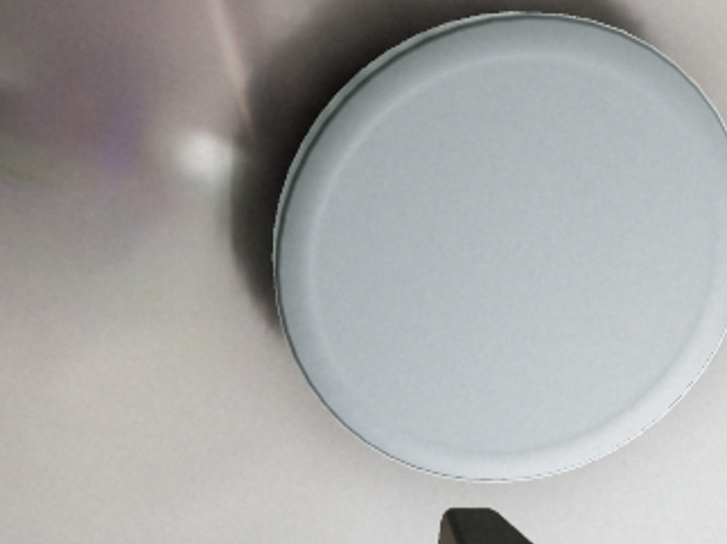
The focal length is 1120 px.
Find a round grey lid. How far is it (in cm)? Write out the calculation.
Pixel: (436, 278)
Endpoints: (512, 11), (512, 480)
Size in pixels = 480 - 11 = 469 px
True size ≈ 6.3 cm
Distance from the camera = focal length × true size / size in pixels = 1120 × 6.3 / 469 = 15.0 cm
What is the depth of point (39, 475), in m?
0.17
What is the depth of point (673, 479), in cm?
17.4
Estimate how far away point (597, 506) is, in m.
0.18
